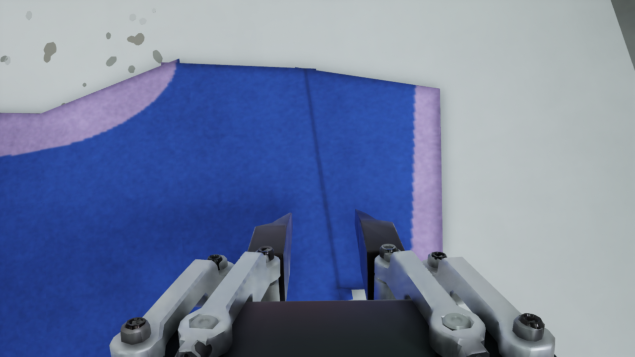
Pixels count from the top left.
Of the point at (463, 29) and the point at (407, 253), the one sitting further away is the point at (463, 29).
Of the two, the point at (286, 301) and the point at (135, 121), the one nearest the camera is the point at (286, 301).
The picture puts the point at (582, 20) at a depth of 26.9 centimeters.
